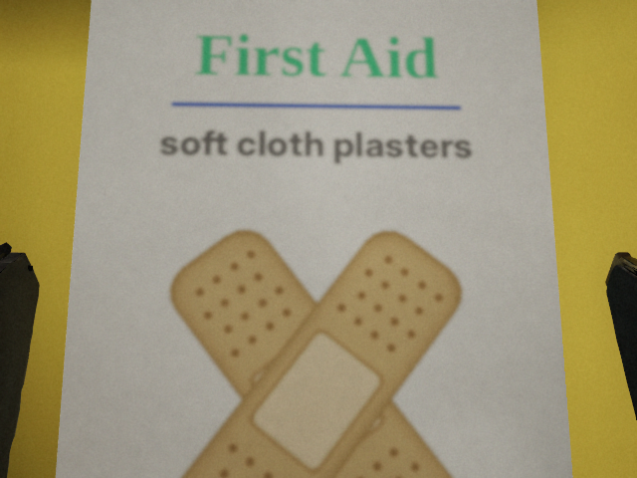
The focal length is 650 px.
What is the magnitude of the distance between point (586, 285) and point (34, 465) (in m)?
0.104

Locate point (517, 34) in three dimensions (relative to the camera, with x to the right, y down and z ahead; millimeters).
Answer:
(28, -29, 93)

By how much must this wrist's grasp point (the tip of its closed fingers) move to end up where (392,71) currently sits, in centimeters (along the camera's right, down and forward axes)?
(1.1, -2.7, 0.0)

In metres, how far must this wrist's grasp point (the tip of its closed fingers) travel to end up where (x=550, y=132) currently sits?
0.062

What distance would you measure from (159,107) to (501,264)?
0.167 feet

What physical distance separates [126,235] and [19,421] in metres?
0.052

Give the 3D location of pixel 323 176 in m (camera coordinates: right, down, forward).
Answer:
(0.001, -0.008, 0.087)

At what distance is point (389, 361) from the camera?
3.26 inches

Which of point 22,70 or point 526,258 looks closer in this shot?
point 526,258

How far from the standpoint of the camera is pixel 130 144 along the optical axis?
0.286ft

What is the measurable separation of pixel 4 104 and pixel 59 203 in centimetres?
2.4

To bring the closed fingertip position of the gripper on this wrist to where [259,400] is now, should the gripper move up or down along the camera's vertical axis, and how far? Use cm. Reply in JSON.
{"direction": "down", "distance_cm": 1.7}

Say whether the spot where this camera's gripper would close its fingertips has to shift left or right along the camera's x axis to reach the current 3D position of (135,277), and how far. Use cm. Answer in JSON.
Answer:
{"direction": "left", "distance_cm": 2.3}

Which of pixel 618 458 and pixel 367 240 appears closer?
pixel 367 240

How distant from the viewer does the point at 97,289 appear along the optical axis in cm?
8.3

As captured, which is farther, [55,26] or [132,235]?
[55,26]

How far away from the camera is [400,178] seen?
0.288ft

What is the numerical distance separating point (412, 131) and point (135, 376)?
0.049 meters

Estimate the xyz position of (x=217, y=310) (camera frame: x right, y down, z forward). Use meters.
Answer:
(-0.013, 0.009, 0.083)

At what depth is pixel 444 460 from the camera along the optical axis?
3.17 inches

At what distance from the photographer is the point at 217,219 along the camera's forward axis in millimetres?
86

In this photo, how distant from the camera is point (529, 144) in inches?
3.52

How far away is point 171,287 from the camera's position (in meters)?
0.084

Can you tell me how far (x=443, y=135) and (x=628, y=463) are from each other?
70 millimetres

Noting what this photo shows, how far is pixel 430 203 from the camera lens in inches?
3.43
